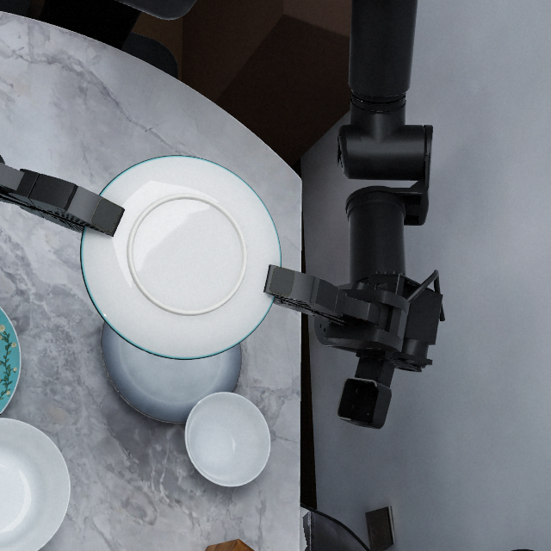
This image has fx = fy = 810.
the small white bowl at column 240, row 455 depth value = 107.4 centimeters.
the teal-rimmed white plate at column 181, row 244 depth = 73.4 centimeters.
the spot at pixel column 90, row 159/the spot at pixel column 343, row 306 closer to camera = The spot at pixel column 343, row 306.
farther from camera (the spot at pixel column 321, row 65 vs the spot at pixel column 150, row 372) = The spot at pixel column 321, row 65.
measured depth of the spot at pixel column 18, row 144 = 111.2 centimeters.
